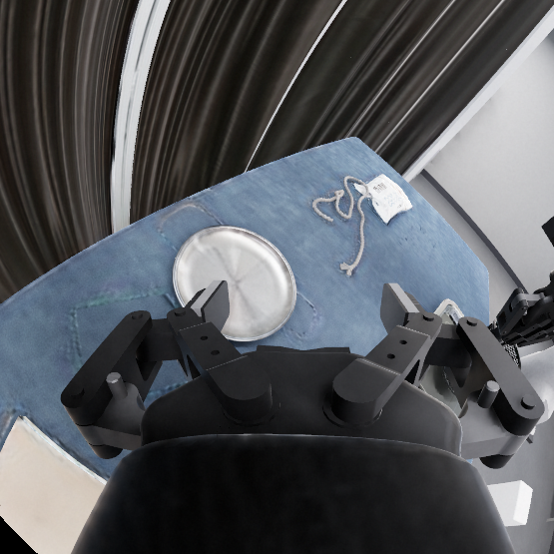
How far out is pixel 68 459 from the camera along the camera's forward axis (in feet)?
0.450

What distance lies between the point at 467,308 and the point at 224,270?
0.513m

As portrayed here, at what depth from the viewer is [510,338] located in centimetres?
24.0

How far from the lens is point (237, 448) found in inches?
1.06

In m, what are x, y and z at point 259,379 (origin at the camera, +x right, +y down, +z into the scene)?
(-0.005, 0.024, 0.062)

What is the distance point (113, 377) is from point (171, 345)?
0.124ft

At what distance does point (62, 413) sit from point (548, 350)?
76.3 cm

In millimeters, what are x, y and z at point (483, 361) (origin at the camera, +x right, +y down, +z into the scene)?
(65, 29, 68)

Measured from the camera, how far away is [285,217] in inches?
15.27

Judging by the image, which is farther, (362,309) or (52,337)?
(362,309)

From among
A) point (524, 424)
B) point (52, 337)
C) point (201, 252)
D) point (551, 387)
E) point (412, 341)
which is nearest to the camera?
point (524, 424)

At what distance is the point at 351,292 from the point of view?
0.367 metres

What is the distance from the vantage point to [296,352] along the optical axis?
8.6cm

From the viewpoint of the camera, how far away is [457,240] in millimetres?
657

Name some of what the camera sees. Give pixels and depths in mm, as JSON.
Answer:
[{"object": "rope", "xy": [361, 236], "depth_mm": 436}, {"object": "white snack bag", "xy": [397, 201], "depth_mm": 541}]

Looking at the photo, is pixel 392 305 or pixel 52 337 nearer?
pixel 392 305

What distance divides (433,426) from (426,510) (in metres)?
0.042

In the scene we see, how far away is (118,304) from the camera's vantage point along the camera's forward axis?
9.08 inches
